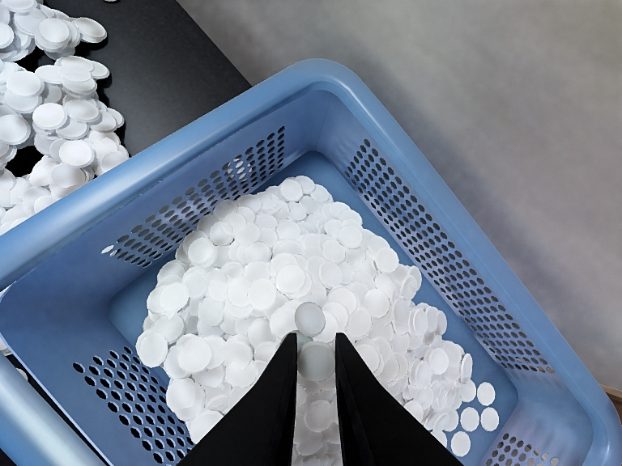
Prompt: Who's farther from the camera here, the white disc at (313,355) or the spot at pixel (259,102)?
Response: The spot at pixel (259,102)

Prompt: Distance of the white disc at (313,355) relative to the blue mesh basket at (66,281)? Answer in centimetres.
Response: About 10.9 cm

Prompt: How far does the camera sit from the spot at pixel (253,316)? Answer in centimetres.
Response: About 14.0 cm

Prompt: Kindly provide the distance between the spot at pixel (259,102) and the spot at pixel (202,318). Answer in centimetres.
Response: About 10.9 cm

